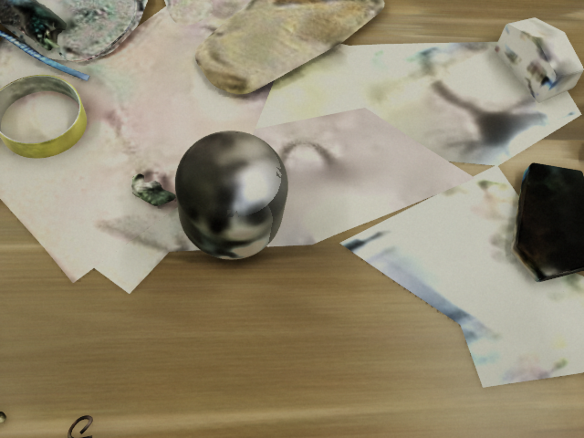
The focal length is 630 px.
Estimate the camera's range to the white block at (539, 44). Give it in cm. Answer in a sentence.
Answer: Relative to the camera, the white block at (539, 44) sits at a depth of 67.3 centimeters.
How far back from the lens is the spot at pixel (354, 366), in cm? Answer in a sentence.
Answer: In this image, the depth of the spot at pixel (354, 366) is roughly 56.4 centimeters.
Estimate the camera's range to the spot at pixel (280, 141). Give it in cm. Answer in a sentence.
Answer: The distance from the camera to the spot at pixel (280, 141) is 65.2 centimeters.
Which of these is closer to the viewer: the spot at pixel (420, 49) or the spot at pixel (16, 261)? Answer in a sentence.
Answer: Of the spot at pixel (420, 49) and the spot at pixel (16, 261), the camera is closer to the spot at pixel (16, 261).
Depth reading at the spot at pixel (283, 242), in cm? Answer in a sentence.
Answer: The camera sees the spot at pixel (283, 242) at a depth of 60.5 centimeters.
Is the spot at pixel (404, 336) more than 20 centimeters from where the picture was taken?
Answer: Yes.
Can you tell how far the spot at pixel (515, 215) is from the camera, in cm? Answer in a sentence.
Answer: The spot at pixel (515, 215) appears at a camera distance of 64.5 centimeters.
